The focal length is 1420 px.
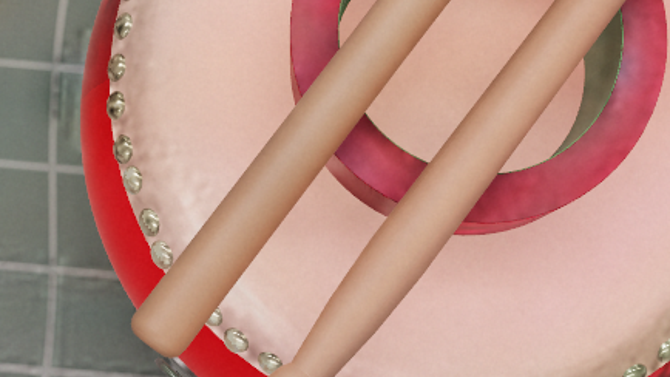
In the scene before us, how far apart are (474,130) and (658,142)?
3.55 inches

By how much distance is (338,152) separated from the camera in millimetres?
375

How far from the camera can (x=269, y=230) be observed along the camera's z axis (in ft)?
1.182

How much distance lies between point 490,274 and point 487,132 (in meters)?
0.071

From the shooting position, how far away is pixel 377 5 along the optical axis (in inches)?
14.47

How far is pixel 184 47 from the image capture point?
0.425 meters

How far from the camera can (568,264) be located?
421 millimetres

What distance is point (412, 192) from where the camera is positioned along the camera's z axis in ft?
1.188

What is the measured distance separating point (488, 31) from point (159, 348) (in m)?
0.147

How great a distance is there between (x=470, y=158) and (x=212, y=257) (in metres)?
0.070

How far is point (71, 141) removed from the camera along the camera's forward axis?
55.2 centimetres

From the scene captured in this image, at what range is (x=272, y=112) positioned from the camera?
42.3 centimetres

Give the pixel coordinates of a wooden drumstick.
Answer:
(203, 294)

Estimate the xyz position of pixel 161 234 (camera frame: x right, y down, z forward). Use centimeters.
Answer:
(-5.2, 1.4, 42.7)

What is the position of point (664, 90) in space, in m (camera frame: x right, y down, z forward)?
(0.100, -0.030, 0.429)
